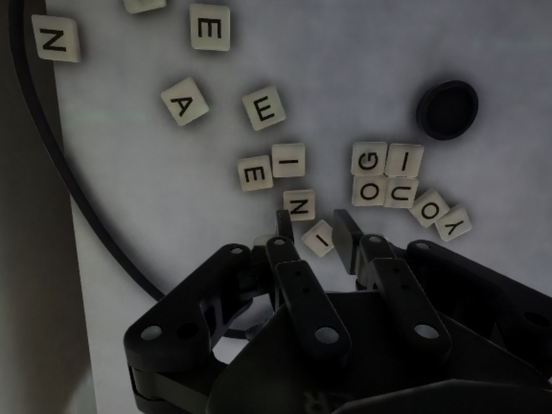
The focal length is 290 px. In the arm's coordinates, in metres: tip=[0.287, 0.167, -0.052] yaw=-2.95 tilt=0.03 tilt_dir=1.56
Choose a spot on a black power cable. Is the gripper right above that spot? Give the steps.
Black power cable: pixel (29, 88)
Where the gripper would land: (306, 218)
Gap right in the picture: about -0.146 m
Gap up in the picture: about 0.078 m
Picture right, in the arm's axes = (cos(yaw), sin(yaw)) = (cos(-2.95), sin(-2.95)) = (-0.982, -0.190)
Picture up, in the arm's axes = (-sin(yaw), cos(yaw)) = (0.190, -0.982)
Move = gap right * picture right + gap up * picture up = -0.146 * (-0.982, -0.190) + 0.078 * (0.190, -0.982) = (0.158, -0.049) m
New position = tip + move = (0.287, 0.167) + (0.158, -0.049) = (0.445, 0.118) m
Length of the move = sqrt(0.158^2 + (-0.049)^2) = 0.165 m
Lined up (within 0.02 m)? 0.165 >= 0.02, so no
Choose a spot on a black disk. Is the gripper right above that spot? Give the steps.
Black disk: pixel (435, 112)
Where the gripper would land: (306, 218)
Gap right in the picture: about 0.069 m
Gap up in the picture: about 0.064 m
Picture right, in the arm's axes = (cos(yaw), sin(yaw)) = (cos(-2.95), sin(-2.95)) = (-0.982, -0.190)
Picture up, in the arm's axes = (-sin(yaw), cos(yaw)) = (0.190, -0.982)
Move = gap right * picture right + gap up * picture up = 0.069 * (-0.982, -0.190) + 0.064 * (0.190, -0.982) = (-0.056, -0.076) m
New position = tip + move = (0.287, 0.167) + (-0.056, -0.076) = (0.231, 0.091) m
Length of the move = sqrt((-0.056)^2 + (-0.076)^2) = 0.094 m
Lined up (within 0.02 m)? 0.094 >= 0.02, so no
